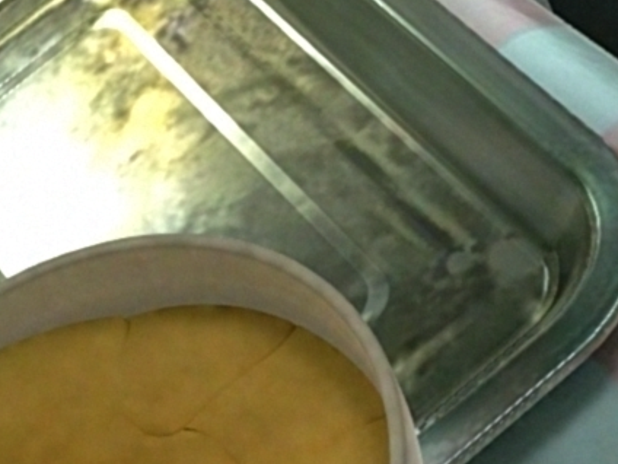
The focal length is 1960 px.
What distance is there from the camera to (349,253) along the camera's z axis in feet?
1.53

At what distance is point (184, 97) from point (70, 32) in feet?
0.17

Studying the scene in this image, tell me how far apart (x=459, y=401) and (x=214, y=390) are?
0.08 meters

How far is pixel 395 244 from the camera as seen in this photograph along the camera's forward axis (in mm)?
461

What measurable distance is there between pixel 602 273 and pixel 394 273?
0.199 feet

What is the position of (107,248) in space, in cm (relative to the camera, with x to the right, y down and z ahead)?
(-3.6, 0.3, 35.7)

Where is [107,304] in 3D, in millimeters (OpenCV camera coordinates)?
(-38, 13, 367)

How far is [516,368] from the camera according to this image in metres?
0.41

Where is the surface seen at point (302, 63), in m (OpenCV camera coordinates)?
(-0.002, -0.043, 0.510)

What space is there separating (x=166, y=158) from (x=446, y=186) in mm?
81

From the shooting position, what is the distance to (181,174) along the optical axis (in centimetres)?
50.3

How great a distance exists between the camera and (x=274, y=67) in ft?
1.68

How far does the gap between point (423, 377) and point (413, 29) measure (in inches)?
3.57

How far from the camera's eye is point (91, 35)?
21.56 inches

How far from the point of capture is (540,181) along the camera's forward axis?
0.44 m

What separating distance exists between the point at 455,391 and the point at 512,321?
0.02 meters

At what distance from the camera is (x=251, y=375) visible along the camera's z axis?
34.6 cm

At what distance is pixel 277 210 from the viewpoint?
19.00 inches
